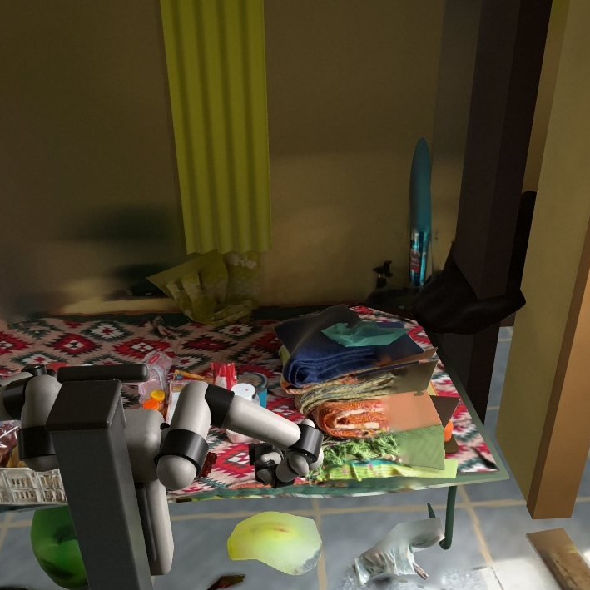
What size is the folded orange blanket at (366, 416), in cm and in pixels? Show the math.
Actual size ≈ 36.6 cm
Endpoints: (316, 422), (435, 410)
Apparent size = √((435 - 316)² + (422 - 410)²) = 120 px
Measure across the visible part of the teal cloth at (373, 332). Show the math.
Actual size ≈ 26.7 cm
Endpoints: (326, 335), (407, 331)
Apparent size = √((407 - 326)² + (335 - 331)²) = 81 px
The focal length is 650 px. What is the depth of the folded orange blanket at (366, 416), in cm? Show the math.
Depth = focal length × actual size / apparent size = 650 × 36.6 / 120 = 198.2 cm
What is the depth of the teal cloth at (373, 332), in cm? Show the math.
Depth = focal length × actual size / apparent size = 650 × 26.7 / 81 = 214.3 cm
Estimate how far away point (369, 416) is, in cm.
197.8
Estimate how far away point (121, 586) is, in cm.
132.3
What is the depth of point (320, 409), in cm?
200.5
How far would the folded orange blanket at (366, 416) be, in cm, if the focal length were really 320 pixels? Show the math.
Depth = focal length × actual size / apparent size = 320 × 36.6 / 120 = 97.6 cm
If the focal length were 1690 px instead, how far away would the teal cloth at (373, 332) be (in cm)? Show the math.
Depth = focal length × actual size / apparent size = 1690 × 26.7 / 81 = 557.1 cm
